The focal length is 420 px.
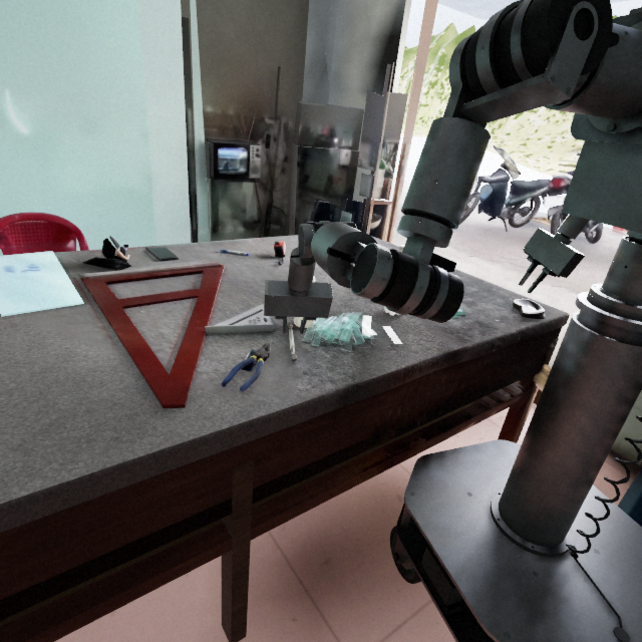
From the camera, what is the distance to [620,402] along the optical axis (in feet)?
2.640

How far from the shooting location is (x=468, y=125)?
0.529 meters

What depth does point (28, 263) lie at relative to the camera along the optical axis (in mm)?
1376

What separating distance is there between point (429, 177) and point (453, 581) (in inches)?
33.19

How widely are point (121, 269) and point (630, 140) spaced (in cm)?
137.9

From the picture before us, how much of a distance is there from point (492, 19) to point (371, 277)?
1.074 feet

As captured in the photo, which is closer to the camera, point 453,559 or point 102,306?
point 453,559

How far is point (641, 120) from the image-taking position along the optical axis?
570mm

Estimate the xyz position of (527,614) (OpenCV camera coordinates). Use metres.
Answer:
(0.419, 0.597, 0.849)

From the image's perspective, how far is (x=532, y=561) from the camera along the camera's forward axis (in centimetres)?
95.8

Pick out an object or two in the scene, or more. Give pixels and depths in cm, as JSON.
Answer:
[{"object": "blue handled pliers", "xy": [261, 352], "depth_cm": 98.0}, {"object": "light blue sheet", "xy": [22, 278], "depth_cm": 126.1}, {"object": "grey speed square", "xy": [247, 325], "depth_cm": 109.5}]

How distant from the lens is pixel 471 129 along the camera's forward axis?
0.530m

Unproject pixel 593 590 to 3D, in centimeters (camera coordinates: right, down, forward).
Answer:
(59.3, 58.7, 90.9)

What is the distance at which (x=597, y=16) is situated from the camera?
43.2 centimetres

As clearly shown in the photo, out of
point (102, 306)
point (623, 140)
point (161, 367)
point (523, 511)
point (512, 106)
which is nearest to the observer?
point (512, 106)

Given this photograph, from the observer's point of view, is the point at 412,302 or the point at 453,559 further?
the point at 453,559

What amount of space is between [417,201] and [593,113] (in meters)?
0.275

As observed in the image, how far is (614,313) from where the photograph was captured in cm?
76.3
